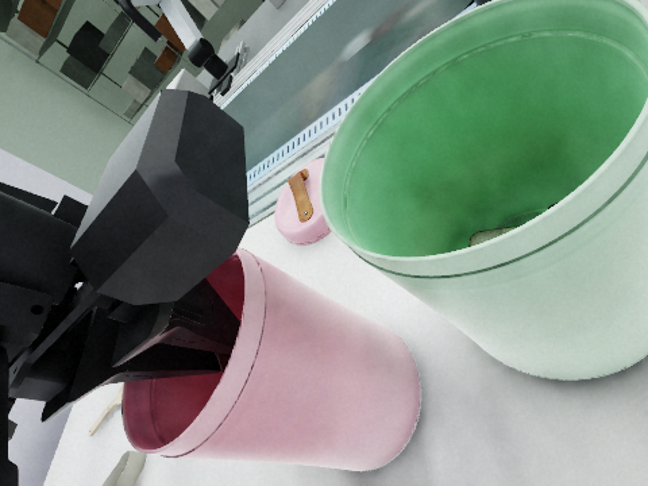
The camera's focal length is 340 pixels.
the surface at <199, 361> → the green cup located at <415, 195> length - 14.9 centimeters.
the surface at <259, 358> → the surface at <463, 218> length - 16.2 centimeters.
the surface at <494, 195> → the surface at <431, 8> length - 34.6 centimeters.
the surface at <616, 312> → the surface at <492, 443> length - 11.3 centimeters.
